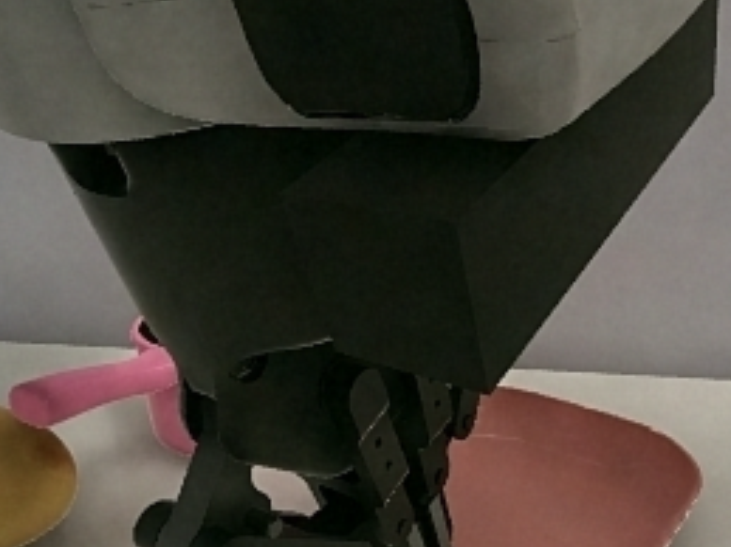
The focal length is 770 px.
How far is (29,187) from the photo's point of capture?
0.486 m

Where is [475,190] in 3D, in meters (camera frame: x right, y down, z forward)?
(0.013, -0.009, 0.084)

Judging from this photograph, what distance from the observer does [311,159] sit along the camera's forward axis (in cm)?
12.8

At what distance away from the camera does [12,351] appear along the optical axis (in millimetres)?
499

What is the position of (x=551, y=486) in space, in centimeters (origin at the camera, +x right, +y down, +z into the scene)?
(8.0, 9.1, 31.2)

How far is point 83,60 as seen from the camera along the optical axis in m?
0.113

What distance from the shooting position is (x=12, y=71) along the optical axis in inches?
4.67

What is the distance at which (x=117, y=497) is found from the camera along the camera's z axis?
33.6 centimetres

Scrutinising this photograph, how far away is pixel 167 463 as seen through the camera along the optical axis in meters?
0.361

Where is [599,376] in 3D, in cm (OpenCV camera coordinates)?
(14.0, 6.1, 43.4)

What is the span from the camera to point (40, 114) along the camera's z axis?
0.398 ft

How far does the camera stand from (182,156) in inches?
4.95
